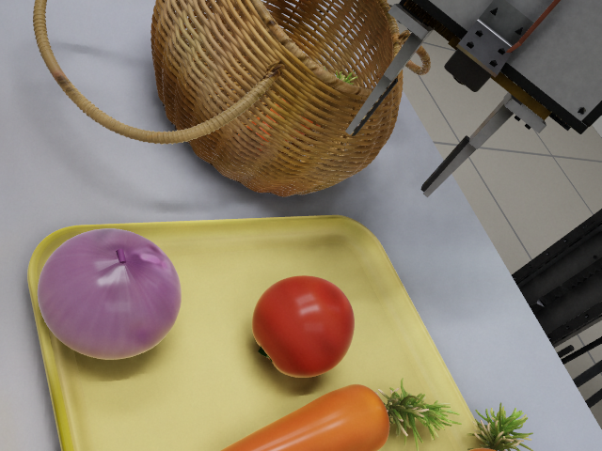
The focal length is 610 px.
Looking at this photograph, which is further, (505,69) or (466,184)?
(466,184)

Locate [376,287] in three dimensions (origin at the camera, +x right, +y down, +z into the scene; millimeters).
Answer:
(66, 54, 535)

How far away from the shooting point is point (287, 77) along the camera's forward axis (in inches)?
17.04

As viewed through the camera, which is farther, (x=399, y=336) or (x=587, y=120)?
(x=399, y=336)

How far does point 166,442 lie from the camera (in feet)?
1.191

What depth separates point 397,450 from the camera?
0.442 metres

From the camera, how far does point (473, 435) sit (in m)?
0.466

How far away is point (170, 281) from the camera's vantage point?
14.27 inches

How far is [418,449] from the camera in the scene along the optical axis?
16.98 inches

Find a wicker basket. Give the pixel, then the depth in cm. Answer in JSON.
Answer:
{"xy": [227, 61], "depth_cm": 44.0}

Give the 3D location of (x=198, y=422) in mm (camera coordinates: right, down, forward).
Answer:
(-64, 123, 380)

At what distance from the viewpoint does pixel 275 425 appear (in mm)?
374

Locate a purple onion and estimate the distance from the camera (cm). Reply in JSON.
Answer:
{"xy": [107, 308], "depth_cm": 33.3}

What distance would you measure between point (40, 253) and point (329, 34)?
1.268 feet

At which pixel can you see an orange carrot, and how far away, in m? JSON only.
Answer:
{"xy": [495, 430], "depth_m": 0.467}

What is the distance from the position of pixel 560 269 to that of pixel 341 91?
2.492 feet

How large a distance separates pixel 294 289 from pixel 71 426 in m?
0.154

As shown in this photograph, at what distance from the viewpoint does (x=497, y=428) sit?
0.453 metres

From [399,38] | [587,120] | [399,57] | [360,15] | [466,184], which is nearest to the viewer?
[587,120]

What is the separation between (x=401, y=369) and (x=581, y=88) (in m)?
0.254

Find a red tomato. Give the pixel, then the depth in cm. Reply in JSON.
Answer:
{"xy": [300, 342], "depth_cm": 38.8}
